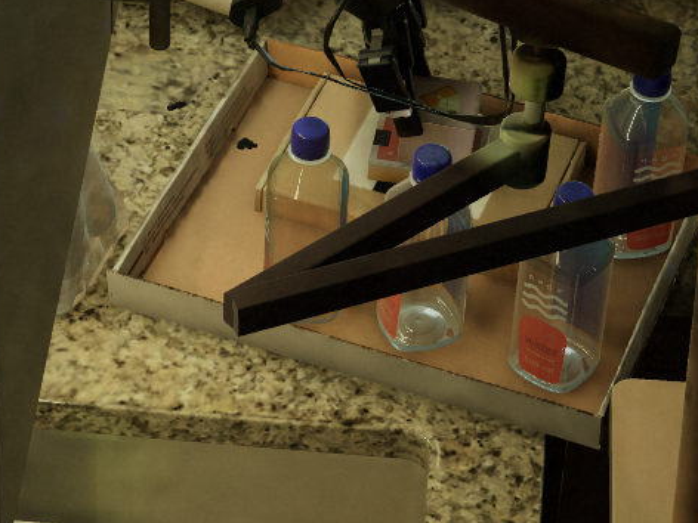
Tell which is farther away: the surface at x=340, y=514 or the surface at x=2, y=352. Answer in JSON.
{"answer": "surface at x=340, y=514"}
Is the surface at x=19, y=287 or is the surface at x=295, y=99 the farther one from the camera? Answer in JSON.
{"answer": "surface at x=295, y=99"}
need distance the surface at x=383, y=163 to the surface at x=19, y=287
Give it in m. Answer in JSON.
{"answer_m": 1.10}
